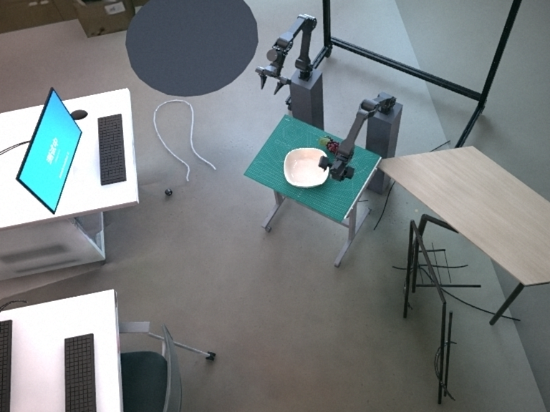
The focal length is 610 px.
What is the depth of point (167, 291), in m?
3.826
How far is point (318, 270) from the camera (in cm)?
379.9
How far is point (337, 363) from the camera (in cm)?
353.1
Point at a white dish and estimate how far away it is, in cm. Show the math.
Location: (308, 174)
Edge pixels: (306, 148), (306, 187)
Apparent size = 187 - 148 = 39 px
Physical size ≈ 21.7 cm
Depth = focal length · physical size / apparent size = 610 · 21.7 / 39 = 339.4 cm
